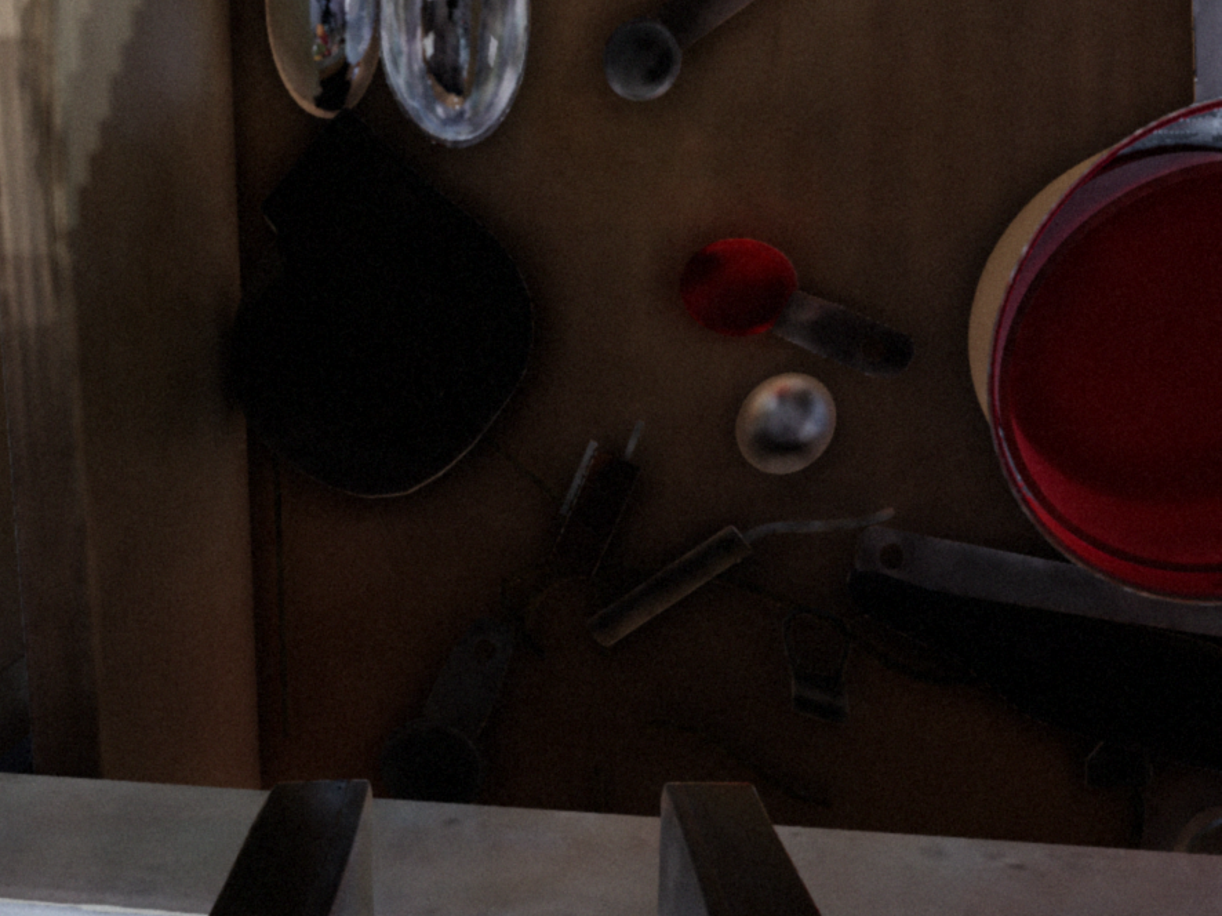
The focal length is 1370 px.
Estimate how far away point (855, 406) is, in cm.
29.4
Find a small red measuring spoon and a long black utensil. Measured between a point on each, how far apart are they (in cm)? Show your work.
Small red measuring spoon: pixel (753, 286), depth ~ 28.9 cm
Long black utensil: pixel (1141, 673), depth ~ 29.3 cm
Offset in the image plane ~ 11.7 cm
Depth offset = 29.3 - 28.9 = 0.4 cm
Straight-line distance = sqrt(offset in the image plane**2 + depth offset**2) = sqrt(11.7**2 + 0.4**2) = 11.7 cm
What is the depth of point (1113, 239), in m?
0.269
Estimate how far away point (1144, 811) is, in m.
0.304
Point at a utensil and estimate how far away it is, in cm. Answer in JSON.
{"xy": [996, 574], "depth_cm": 29.3}
